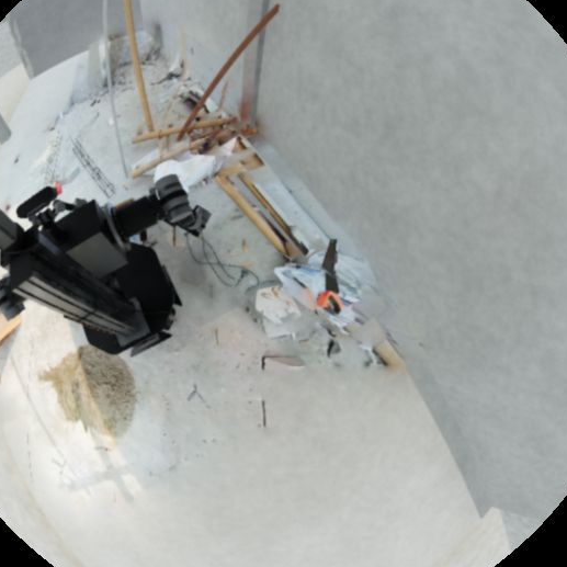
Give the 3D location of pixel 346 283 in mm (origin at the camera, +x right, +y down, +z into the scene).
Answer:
(380, 2, 1517)

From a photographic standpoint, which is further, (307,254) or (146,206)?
(307,254)

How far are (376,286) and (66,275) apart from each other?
5.232ft

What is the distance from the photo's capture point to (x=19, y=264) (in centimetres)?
35.5

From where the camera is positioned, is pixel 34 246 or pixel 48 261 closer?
pixel 34 246

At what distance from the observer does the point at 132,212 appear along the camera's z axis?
0.758 m

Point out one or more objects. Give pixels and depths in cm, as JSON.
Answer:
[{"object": "bamboo scaffolding", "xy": [204, 124], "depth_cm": 173.3}, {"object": "orange handle", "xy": [326, 301], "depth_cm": 143.9}, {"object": "crumpled plastic sack", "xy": [358, 279], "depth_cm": 153.8}, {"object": "bamboo poles", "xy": [247, 204], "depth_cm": 161.2}]

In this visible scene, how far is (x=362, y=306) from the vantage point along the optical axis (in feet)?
4.883

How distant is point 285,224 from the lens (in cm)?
162.3

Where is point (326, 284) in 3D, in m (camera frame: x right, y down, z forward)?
(0.251, 0.007, 1.480)

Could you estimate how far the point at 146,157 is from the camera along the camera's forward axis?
5.628 ft

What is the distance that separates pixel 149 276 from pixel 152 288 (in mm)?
67

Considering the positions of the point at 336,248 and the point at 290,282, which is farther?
the point at 336,248

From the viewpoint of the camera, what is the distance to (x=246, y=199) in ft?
5.334

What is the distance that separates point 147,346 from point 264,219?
3.403 feet

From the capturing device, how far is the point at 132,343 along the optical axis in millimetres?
1011

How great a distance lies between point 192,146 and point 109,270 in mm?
1267

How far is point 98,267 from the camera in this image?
2.570 feet
